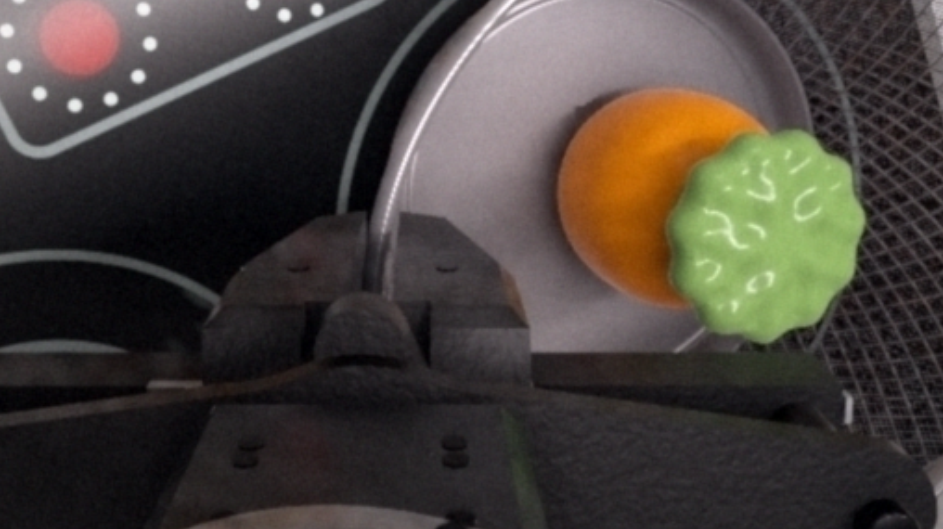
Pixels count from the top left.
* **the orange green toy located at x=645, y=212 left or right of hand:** Right.
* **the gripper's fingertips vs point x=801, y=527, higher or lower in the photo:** Higher.
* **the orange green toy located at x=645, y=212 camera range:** 183 millimetres.
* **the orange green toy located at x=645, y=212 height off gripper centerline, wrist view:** 8 millimetres up.
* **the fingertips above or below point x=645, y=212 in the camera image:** Below.
